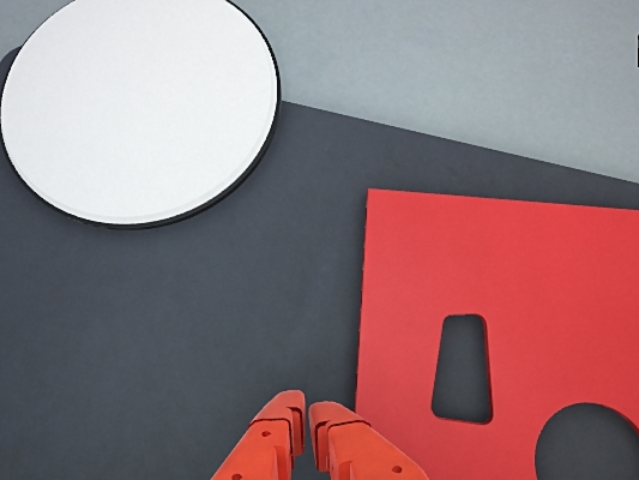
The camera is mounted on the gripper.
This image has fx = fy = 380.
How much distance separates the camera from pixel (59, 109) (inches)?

5.7 inches

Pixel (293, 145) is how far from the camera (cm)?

14.8 centimetres

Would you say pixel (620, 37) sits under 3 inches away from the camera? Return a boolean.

false

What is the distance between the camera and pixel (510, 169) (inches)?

5.8 inches

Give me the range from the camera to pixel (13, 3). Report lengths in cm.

16.7 centimetres

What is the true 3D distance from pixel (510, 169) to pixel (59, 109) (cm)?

17.2 centimetres

